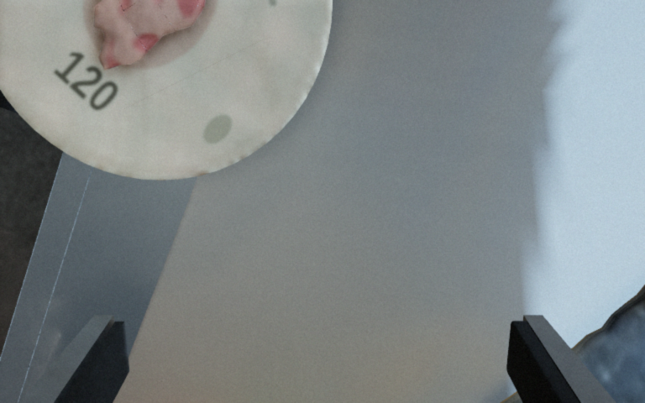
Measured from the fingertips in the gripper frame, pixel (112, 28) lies 5.2 cm to the left, 6.4 cm up and 4.5 cm forward.
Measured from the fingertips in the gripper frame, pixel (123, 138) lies 5.3 cm to the left, 3.6 cm up and 4.7 cm forward.
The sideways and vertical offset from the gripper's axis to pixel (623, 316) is 8.8 cm to the right and 1.5 cm down.
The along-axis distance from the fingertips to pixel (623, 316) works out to 4.2 cm.
